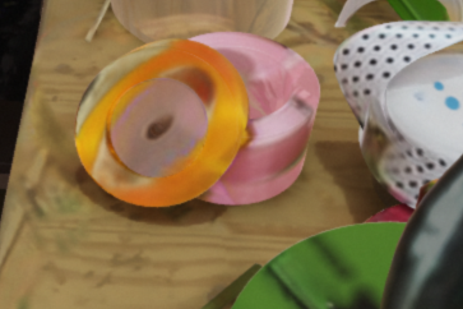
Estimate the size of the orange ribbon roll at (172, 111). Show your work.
Physical size ≈ 7.2 cm
Edge pixels: (99, 185), (225, 58)
Apparent size = √((225 − 99)² + (185 − 58)²) = 179 px
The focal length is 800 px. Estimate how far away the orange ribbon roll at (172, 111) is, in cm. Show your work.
Depth = focal length × physical size / apparent size = 800 × 7.2 / 179 = 32.2 cm
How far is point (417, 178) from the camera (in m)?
0.29
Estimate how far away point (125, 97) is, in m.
0.32
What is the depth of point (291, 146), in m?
0.33
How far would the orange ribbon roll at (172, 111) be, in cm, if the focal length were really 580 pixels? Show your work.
Depth = focal length × physical size / apparent size = 580 × 7.2 / 179 = 23.3 cm
